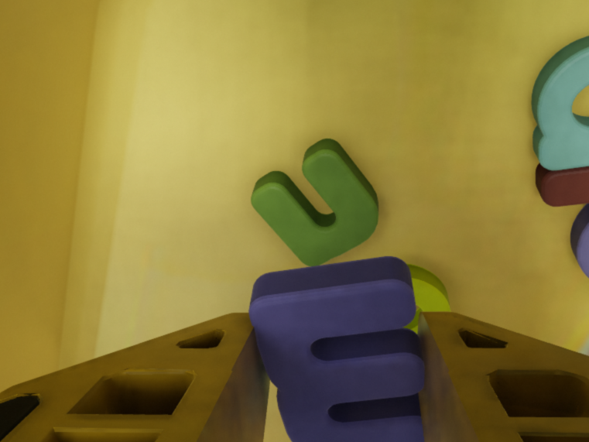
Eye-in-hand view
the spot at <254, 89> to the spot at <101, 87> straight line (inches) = 1.2
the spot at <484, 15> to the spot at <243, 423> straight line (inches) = 3.2
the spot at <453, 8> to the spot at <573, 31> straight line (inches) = 0.9
